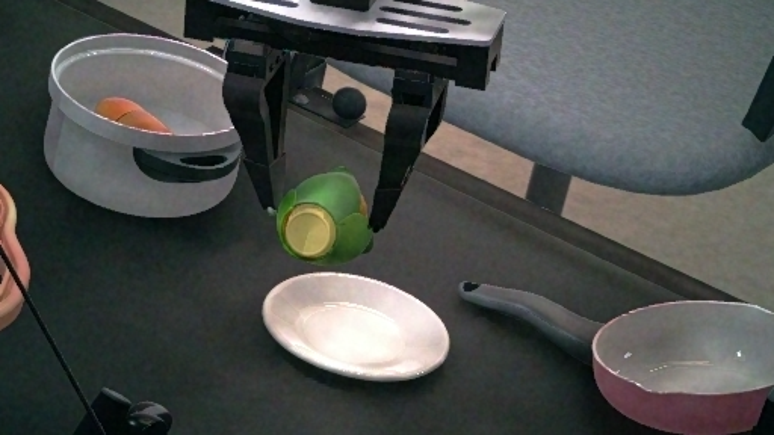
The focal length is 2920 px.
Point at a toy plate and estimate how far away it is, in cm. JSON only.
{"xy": [331, 340], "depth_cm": 150.8}
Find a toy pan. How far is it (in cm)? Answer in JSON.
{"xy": [679, 381], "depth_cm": 154.0}
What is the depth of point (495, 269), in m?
1.616
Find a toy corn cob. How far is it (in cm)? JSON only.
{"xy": [337, 206], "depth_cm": 140.9}
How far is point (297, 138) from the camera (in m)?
1.701
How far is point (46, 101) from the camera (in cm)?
167.4
